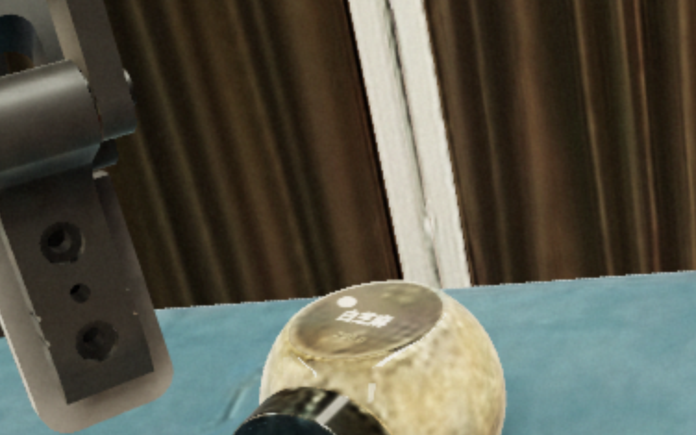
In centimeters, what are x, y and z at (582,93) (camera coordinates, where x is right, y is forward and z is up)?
(17.6, 87.1, 9.3)

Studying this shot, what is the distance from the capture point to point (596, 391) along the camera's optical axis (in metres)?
0.485

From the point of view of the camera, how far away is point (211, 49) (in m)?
0.925

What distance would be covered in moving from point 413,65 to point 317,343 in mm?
481

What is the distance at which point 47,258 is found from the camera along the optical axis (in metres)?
0.179

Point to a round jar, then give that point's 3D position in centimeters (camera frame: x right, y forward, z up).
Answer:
[410,363], at (2.2, 40.5, -5.1)

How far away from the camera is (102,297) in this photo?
0.181 metres

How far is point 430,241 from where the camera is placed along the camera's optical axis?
933 mm

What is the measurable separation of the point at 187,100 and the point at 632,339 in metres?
0.522

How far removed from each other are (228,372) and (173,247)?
0.453 metres

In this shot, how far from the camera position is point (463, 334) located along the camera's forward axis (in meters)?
0.421

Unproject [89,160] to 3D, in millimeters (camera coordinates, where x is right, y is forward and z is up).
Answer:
(-36, 172, 8)

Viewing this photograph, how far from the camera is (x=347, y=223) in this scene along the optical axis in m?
0.951

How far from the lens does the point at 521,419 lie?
1.568 feet
